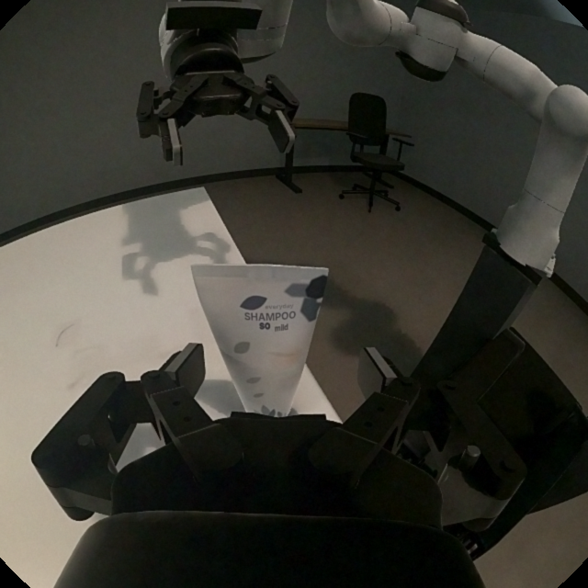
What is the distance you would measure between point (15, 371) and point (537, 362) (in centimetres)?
122.2

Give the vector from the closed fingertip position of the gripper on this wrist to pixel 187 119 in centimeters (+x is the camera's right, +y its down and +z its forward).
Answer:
(-8.9, -19.3, 4.9)

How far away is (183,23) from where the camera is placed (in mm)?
144

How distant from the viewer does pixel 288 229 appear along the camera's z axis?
2.05 meters

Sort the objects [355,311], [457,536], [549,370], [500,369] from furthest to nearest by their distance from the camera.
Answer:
[355,311] → [549,370] → [500,369] → [457,536]

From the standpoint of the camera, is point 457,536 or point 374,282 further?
point 374,282

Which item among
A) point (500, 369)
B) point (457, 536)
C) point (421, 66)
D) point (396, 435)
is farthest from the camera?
point (500, 369)

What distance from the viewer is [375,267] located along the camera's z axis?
1731 millimetres

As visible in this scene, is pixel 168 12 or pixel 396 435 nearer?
pixel 396 435

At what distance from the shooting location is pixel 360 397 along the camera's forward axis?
1031 millimetres

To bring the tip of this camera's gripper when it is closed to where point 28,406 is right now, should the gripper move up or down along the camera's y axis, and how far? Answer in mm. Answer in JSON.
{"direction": "down", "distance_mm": 84}

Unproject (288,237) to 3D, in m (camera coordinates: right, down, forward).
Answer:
(-0.037, -0.411, 1.948)

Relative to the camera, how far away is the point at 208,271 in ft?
0.38

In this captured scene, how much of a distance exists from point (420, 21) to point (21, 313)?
2.833ft

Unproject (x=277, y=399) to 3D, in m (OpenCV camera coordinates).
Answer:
(-0.010, 0.067, 0.165)

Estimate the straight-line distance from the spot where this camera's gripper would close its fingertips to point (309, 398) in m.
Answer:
0.10

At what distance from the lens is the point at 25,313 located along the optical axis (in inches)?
10.43

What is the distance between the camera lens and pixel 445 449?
0.08 metres

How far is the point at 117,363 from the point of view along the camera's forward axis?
0.776ft

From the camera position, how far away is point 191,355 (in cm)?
12.1

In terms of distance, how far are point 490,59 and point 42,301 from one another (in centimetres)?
90.4

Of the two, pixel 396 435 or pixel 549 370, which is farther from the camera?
pixel 549 370

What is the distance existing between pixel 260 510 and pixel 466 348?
73.7cm

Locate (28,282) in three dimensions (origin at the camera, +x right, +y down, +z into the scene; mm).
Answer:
(-468, -20, 315)

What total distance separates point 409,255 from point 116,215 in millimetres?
1874

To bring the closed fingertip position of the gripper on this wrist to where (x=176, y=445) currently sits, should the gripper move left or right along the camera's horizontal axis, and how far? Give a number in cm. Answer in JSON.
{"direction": "left", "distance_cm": 2.3}

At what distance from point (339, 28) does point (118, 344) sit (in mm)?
593
